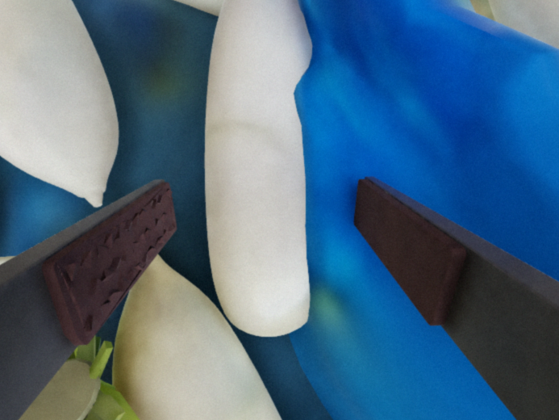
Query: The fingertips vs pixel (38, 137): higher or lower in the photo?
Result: The fingertips are lower in the photo.
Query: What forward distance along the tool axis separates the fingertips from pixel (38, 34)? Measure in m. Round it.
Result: 0.04m along the approach axis.
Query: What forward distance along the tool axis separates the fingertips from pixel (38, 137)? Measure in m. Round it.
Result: 0.02m along the approach axis.
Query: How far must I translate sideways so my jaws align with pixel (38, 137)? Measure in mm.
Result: I'd say 94mm left.
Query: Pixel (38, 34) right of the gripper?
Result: Nope.
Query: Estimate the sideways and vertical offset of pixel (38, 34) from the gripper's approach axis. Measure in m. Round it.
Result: Shift 0.09m left and 0.06m up.
